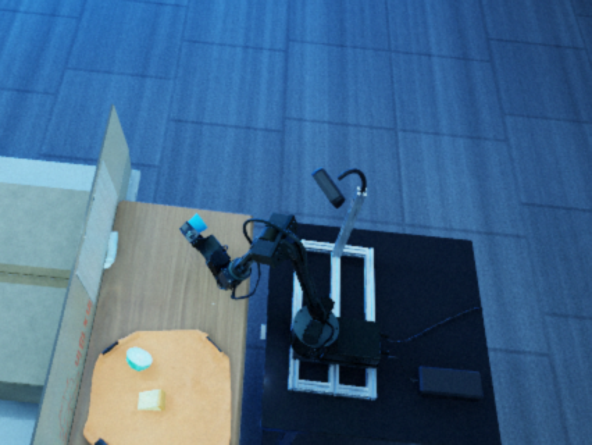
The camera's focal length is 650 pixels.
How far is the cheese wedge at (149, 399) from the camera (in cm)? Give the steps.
Real size ≈ 6.0 cm
Endpoints: (138, 399), (165, 399)
Apparent size = 165 − 138 = 27 px
Distance = focal length × real size / apparent size = 650 × 6.0 / 27 = 144.4 cm
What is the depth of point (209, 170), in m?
2.678
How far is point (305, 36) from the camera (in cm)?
315.3
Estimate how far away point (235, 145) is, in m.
2.759
